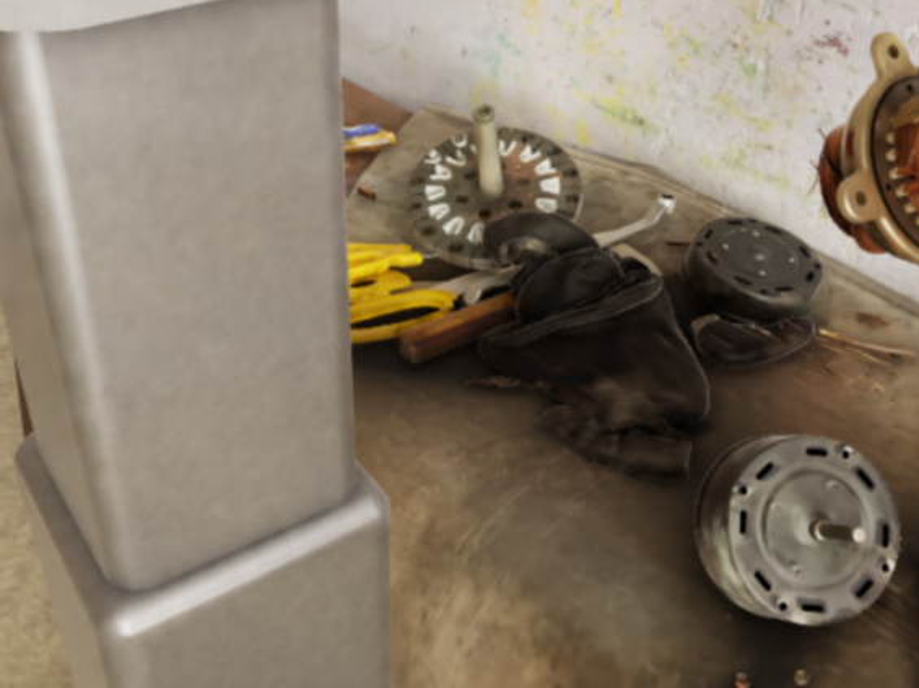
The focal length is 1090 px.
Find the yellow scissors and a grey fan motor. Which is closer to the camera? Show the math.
Yellow scissors: pixel (373, 256), depth: about 80.6 cm
Grey fan motor: pixel (817, 490), depth: about 53.4 cm
Compare the depths: 53.4 < 80.6
Closer: grey fan motor
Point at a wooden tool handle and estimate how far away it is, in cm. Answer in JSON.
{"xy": [477, 317], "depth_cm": 74.3}
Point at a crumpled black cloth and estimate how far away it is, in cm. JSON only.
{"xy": [560, 324], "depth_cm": 71.5}
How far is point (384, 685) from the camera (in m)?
0.470
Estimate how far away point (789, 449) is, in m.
0.537
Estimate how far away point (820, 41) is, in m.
0.775
